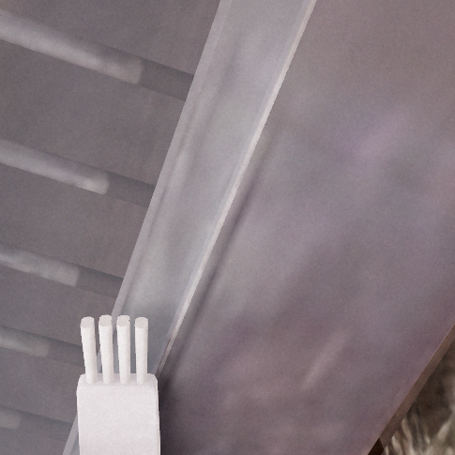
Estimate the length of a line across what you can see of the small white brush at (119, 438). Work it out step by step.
Real size ≈ 1.5 cm
Edges: (79, 441), (159, 437)
Apparent size = √((159 − 79)² + (441 − 437)²) = 80 px
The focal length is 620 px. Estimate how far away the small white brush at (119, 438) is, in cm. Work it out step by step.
Depth = focal length × real size / apparent size = 620 × 1.5 / 80 = 11.6 cm
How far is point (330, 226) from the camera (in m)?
0.101
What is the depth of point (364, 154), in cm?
9.5
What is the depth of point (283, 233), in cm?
10.2
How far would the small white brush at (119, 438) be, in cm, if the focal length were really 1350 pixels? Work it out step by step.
Depth = focal length × real size / apparent size = 1350 × 1.5 / 80 = 25.3 cm
